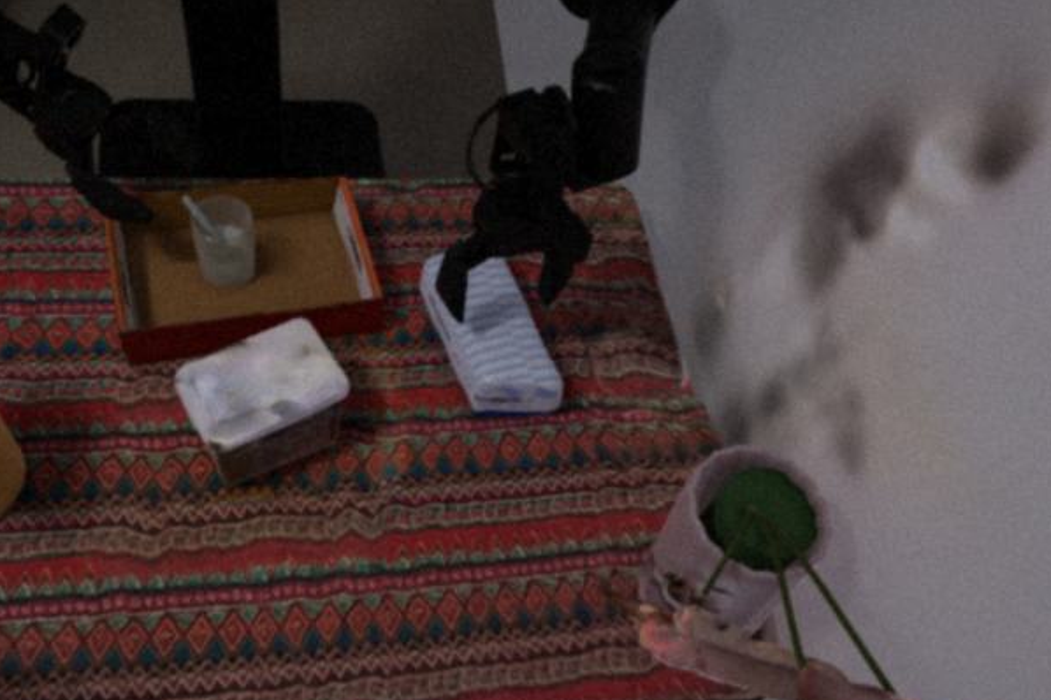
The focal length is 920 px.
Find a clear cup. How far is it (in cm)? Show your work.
Position in the image: (225, 266)
Opposite edges: (219, 195), (226, 288)
Span in the image = √((226 - 219)² + (288 - 195)²) = 93 px
Physical span ≈ 11.7 cm
Distance = focal length · physical span / span in the image = 920 · 11.7 / 93 = 115.7 cm
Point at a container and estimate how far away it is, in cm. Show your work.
Position in the image: (304, 430)
Opposite edges: (216, 466), (339, 424)
Span in the image = √((339 - 216)² + (466 - 424)²) = 130 px
Physical span ≈ 14.8 cm
Distance = focal length · physical span / span in the image = 920 · 14.8 / 130 = 104.7 cm
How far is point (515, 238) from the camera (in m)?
1.010
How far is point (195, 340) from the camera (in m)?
1.140
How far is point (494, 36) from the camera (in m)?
2.714
